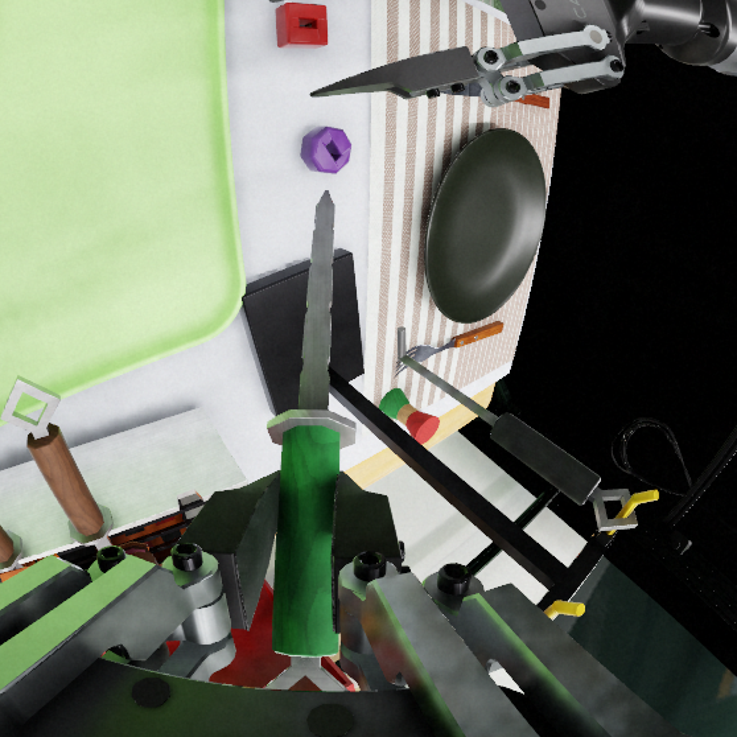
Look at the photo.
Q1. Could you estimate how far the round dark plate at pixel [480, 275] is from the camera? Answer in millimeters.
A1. 415 millimeters

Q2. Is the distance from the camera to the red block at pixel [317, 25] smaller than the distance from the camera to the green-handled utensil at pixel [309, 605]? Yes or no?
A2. no

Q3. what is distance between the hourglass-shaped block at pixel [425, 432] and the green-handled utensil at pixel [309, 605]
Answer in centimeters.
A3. 31.7 centimeters

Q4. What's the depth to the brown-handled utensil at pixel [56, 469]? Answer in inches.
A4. 5.3 inches

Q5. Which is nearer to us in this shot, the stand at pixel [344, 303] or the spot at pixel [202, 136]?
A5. the spot at pixel [202, 136]

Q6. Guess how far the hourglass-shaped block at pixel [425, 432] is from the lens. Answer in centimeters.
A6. 39.6 centimeters

